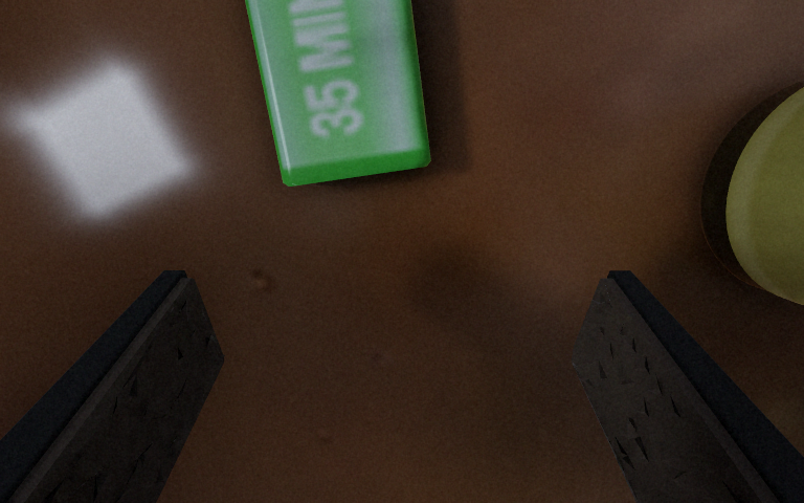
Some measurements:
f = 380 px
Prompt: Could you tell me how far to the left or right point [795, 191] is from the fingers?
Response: Right by 105 millimeters.

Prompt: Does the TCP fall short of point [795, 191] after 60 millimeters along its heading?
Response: No.

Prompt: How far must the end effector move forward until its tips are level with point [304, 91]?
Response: 58 millimeters.

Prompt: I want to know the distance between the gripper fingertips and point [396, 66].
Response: 73 millimeters.

